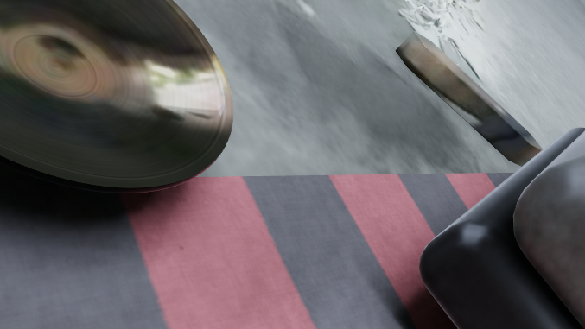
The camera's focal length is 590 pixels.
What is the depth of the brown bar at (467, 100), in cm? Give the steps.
Physical span: about 5.1 cm
Edges: (456, 112), (480, 87)
Apparent span = sqrt((480 - 456)^2 + (112 - 87)^2) = 35 px
Distance from the camera = focal length * physical span / apparent span = 590 * 5.1 / 35 = 86.0 cm
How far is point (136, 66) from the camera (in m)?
0.388
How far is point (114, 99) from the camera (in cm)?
36.1
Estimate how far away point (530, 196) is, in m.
0.381
